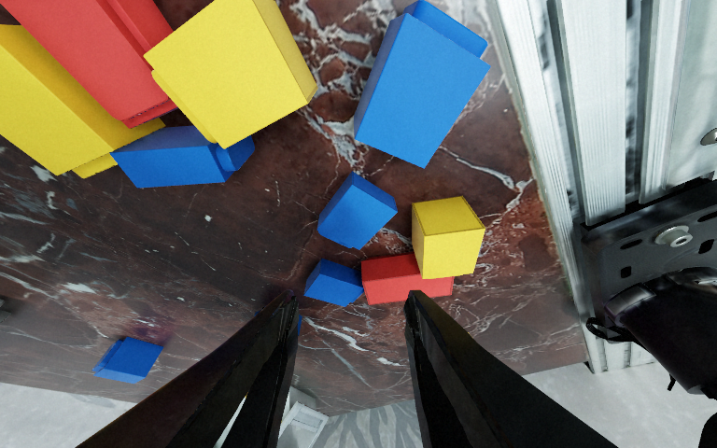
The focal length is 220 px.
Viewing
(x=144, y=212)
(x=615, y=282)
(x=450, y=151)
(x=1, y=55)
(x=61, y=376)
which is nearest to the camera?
(x=1, y=55)

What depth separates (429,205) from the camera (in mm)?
138

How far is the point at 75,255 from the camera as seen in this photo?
165 millimetres

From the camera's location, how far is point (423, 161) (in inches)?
3.58

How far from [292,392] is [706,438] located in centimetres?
42.6

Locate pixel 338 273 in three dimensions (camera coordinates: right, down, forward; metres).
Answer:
(-0.015, 0.038, 0.171)

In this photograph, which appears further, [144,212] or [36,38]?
[144,212]

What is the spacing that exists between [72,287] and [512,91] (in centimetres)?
34.8

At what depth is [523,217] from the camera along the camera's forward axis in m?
0.15

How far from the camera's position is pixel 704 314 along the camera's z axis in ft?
0.47

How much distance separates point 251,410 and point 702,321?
0.26 metres

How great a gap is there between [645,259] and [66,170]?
1.046 ft

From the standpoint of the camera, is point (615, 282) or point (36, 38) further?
point (615, 282)

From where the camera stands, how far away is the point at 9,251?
161 millimetres

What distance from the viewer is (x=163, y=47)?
6.6cm

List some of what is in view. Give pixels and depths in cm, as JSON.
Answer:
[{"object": "narrow blue toy brick", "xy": [184, 156], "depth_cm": 8.7}, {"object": "yellow toy brick", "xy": [449, 249], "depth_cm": 12.5}]

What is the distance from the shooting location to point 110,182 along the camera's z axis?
12.8 cm

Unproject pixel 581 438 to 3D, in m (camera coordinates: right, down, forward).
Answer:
(0.032, 0.030, 0.032)
